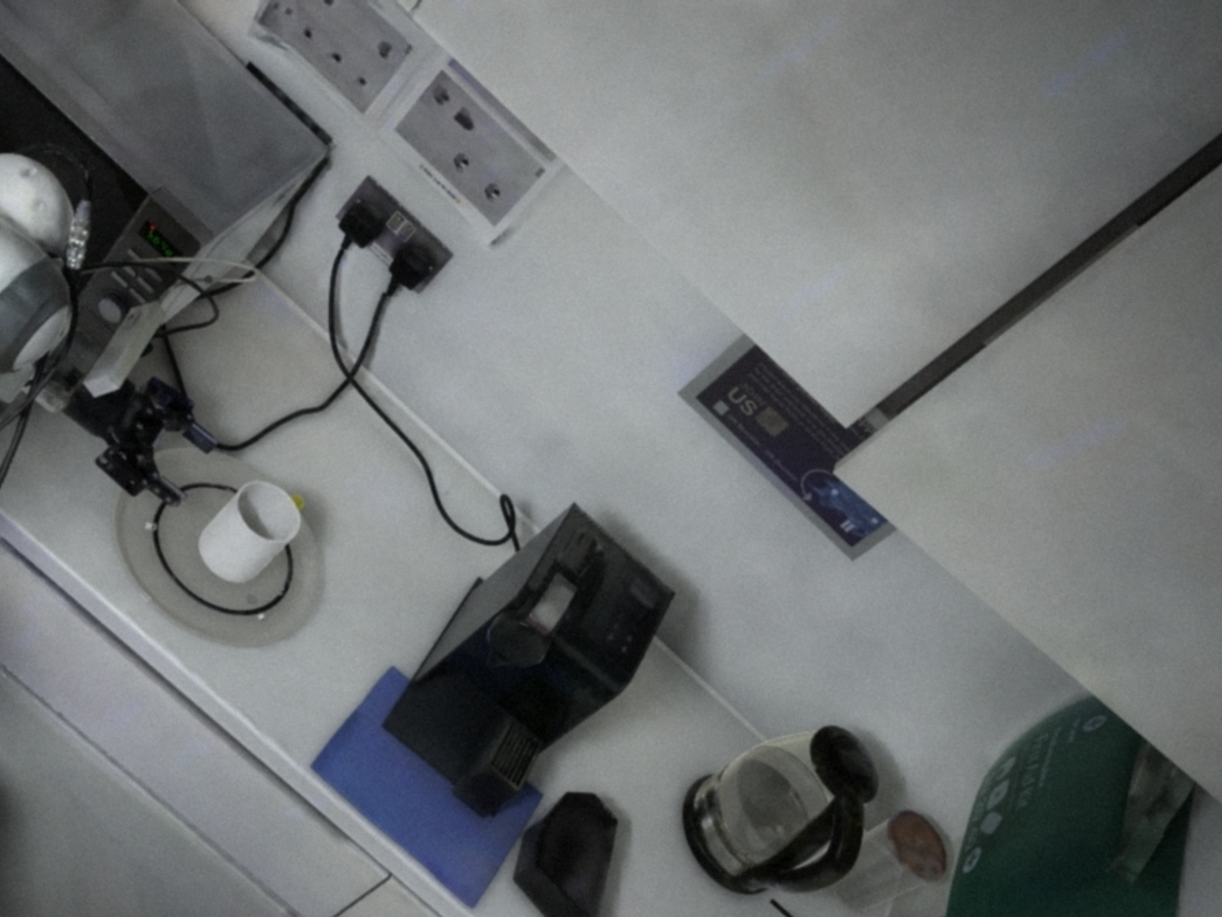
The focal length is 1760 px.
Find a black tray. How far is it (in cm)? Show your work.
Location: (571, 856)
Edge pixels: (517, 854), (608, 872)
Span in pixels = √((608 - 517)² + (872 - 854)²) = 93 px
Physical span ≈ 11.1 cm
Depth = focal length · physical span / span in pixels = 1760 · 11.1 / 93 = 210.1 cm
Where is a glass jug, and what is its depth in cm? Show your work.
Location: (810, 801)
Edge pixels: (687, 841), (876, 794)
Span in pixels = √((876 - 687)² + (841 - 794)²) = 195 px
Physical span ≈ 26.1 cm
Depth = focal length · physical span / span in pixels = 1760 · 26.1 / 195 = 235.6 cm
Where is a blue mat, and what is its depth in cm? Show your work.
Location: (400, 805)
Edge pixels: (349, 716), (508, 852)
Span in pixels = √((508 - 349)² + (852 - 716)²) = 209 px
Physical span ≈ 25.1 cm
Depth = focal length · physical span / span in pixels = 1760 · 25.1 / 209 = 211.4 cm
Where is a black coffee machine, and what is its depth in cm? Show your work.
Location: (533, 633)
Edge pixels: (427, 764), (628, 551)
Span in pixels = √((628 - 427)² + (764 - 551)²) = 293 px
Physical span ≈ 35.4 cm
Depth = focal length · physical span / span in pixels = 1760 · 35.4 / 293 = 212.6 cm
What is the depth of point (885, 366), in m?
1.78
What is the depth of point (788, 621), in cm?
237.3
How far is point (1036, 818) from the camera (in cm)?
201.6
